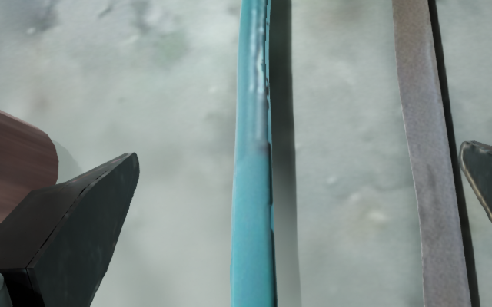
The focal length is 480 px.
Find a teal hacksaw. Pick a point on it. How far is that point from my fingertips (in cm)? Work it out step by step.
Where the fingertips would meet: pixel (294, 145), depth: about 13.7 cm
Teal hacksaw: pixel (430, 113), depth: about 25.0 cm
Forward = object depth - fingertip depth = 25.0 - 13.7 = 11.3 cm
Right of the fingertips: about 8.2 cm
Down from the fingertips: about -1.8 cm
Distance = sqrt(forward^2 + right^2 + down^2) = sqrt(11.3^2 + 8.2^2 + (-1.8)^2) = 14.1 cm
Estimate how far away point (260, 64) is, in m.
0.252
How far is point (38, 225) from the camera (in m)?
0.086
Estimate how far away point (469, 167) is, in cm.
12.2
